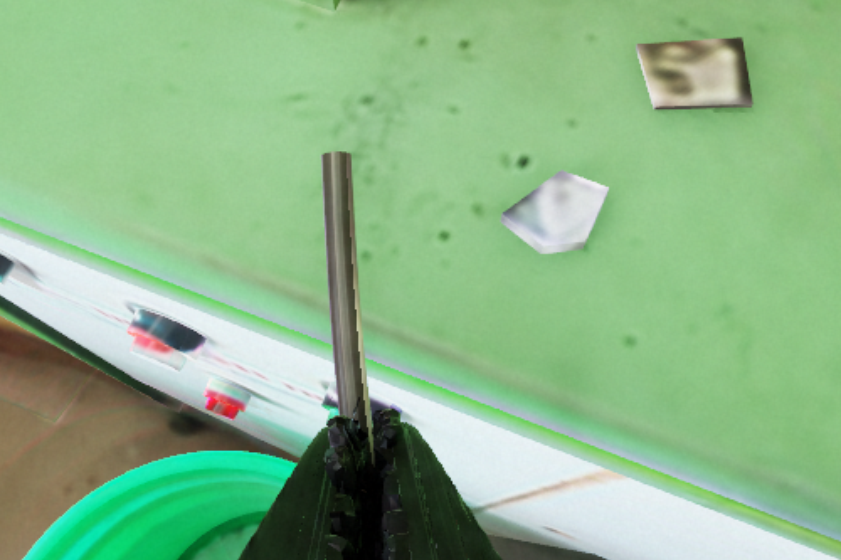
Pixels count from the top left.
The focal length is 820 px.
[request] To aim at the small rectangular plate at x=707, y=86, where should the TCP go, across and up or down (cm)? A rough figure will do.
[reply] 8 cm to the right, 1 cm up
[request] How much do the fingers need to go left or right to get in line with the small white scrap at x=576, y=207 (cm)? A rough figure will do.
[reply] 4 cm to the right
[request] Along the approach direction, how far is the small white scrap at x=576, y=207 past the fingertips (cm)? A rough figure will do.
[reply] 8 cm
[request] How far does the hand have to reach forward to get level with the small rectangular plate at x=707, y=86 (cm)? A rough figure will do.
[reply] 10 cm
